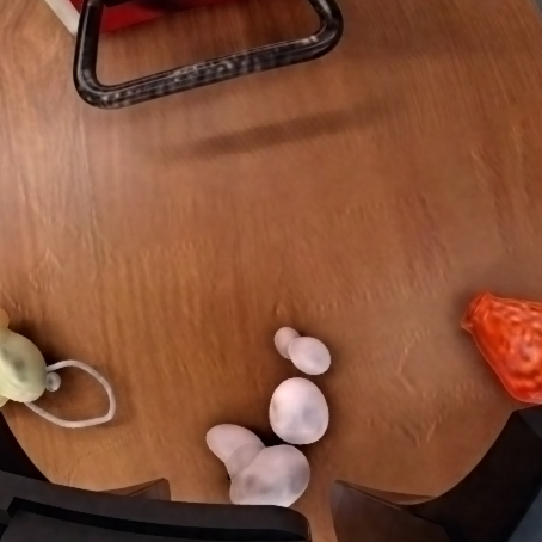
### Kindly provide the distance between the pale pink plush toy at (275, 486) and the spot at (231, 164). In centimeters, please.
About 12.6 centimeters

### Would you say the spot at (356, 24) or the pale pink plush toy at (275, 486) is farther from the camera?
The spot at (356, 24)

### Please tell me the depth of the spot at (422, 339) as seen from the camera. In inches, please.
About 6.6 inches

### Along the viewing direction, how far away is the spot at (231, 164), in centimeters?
About 16.6 centimeters

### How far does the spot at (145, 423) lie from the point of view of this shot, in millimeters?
About 165 millimeters

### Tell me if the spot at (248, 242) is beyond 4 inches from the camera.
Yes

